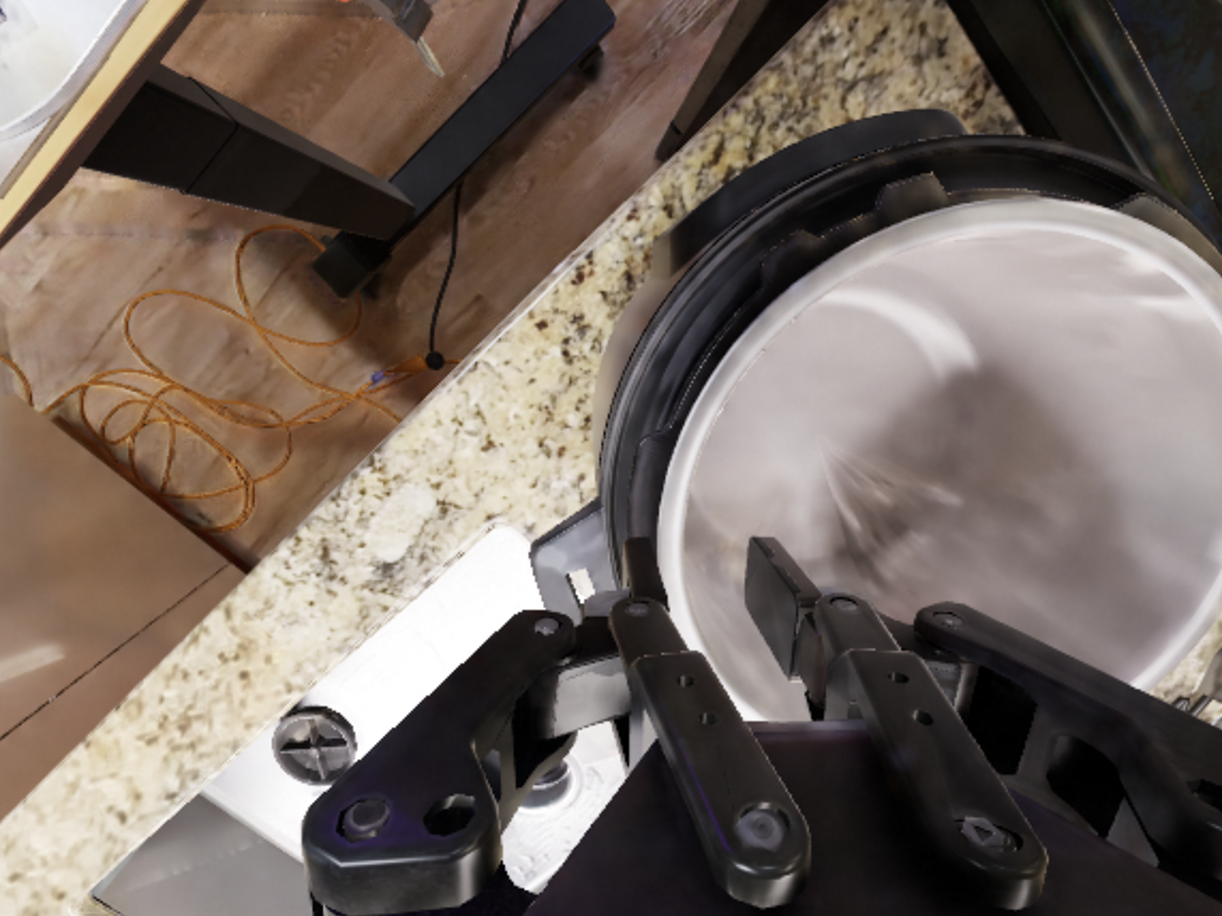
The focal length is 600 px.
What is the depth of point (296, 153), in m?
0.598
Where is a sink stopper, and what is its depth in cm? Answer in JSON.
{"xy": [298, 747], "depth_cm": 61.7}
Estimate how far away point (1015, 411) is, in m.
0.290
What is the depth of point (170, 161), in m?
0.467
